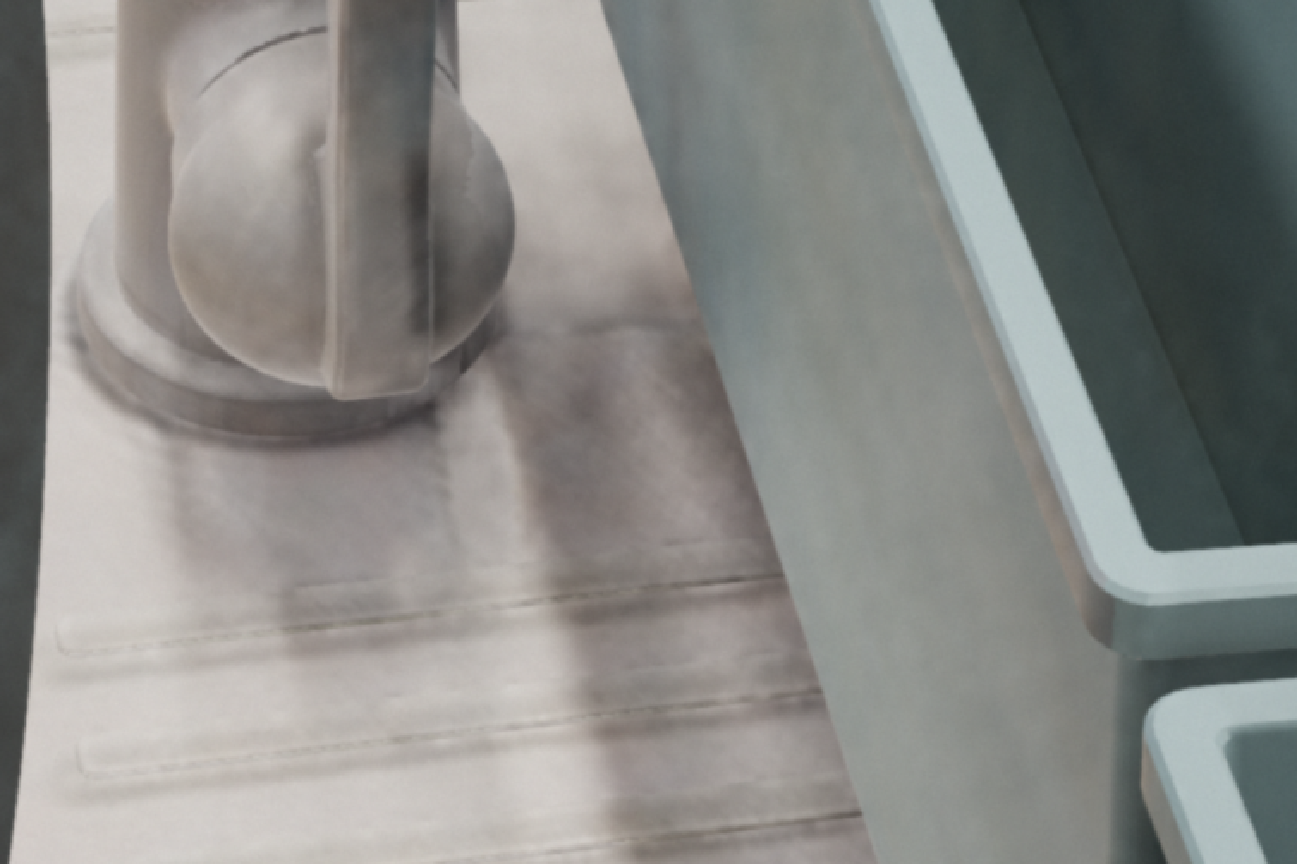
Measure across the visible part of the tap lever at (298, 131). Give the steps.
Physical size ≈ 3.2 cm
Edge pixels: (171, 156), (460, 100)
Apparent size = √((460 − 171)² + (156 − 100)²) = 294 px
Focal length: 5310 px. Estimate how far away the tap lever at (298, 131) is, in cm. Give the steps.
Distance from the camera = focal length × physical size / apparent size = 5310 × 3.2 / 294 = 57.8 cm
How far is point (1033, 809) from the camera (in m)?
0.415
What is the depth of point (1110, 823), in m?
0.385
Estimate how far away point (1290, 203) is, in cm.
44.2
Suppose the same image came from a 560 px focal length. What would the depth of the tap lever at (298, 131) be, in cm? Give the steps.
Distance from the camera = focal length × physical size / apparent size = 560 × 3.2 / 294 = 6.1 cm
